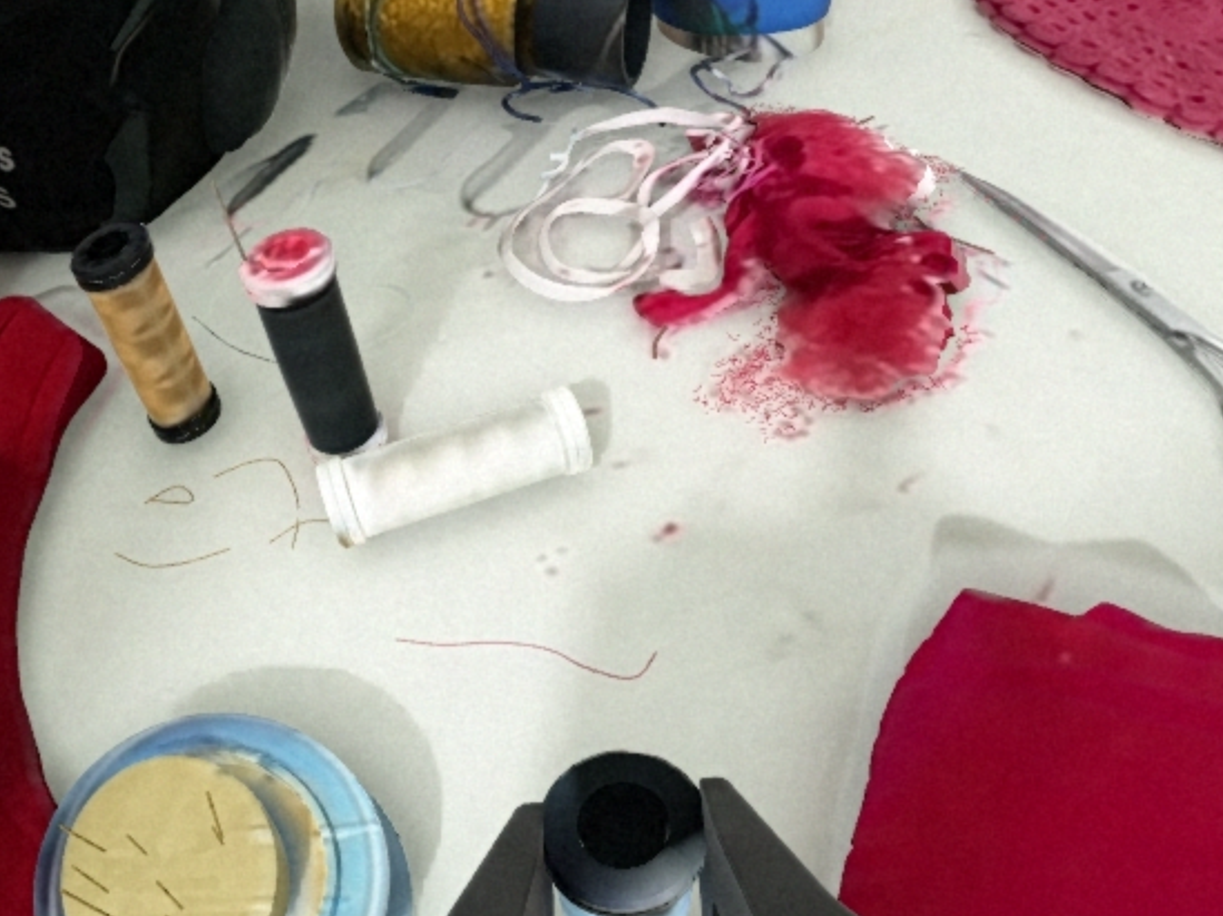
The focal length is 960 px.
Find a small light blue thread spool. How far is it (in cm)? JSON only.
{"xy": [624, 914], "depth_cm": 10.2}
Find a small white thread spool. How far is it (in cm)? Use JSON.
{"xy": [509, 440], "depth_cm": 19.8}
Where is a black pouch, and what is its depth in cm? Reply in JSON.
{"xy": [72, 145], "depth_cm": 24.4}
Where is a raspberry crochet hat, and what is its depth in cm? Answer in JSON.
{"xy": [1148, 32], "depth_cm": 33.0}
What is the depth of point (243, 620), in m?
0.197
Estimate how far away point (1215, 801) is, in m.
0.132
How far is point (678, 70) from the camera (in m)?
0.320
